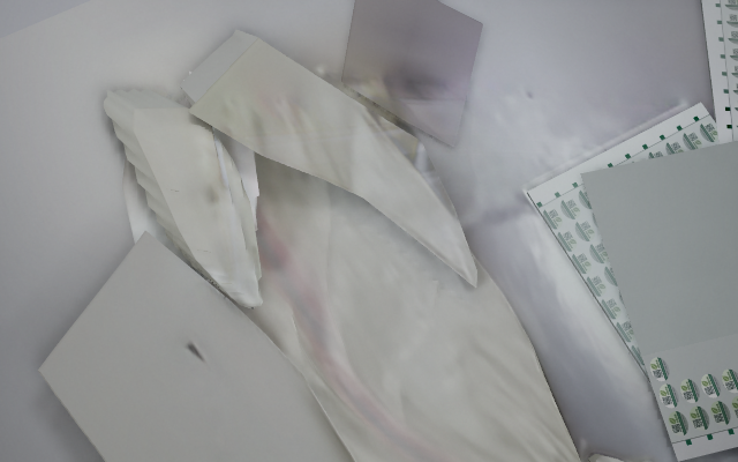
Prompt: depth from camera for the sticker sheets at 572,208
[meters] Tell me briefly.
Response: Close to 1.58m.

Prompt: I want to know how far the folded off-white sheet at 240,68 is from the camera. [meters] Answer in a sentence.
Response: Its depth is about 1.56m.

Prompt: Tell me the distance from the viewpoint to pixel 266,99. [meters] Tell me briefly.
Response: Approximately 1.55m.

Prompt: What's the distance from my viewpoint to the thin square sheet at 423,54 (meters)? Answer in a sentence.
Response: It's about 1.63m away.

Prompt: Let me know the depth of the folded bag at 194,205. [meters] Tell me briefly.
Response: Depth: 1.50m.

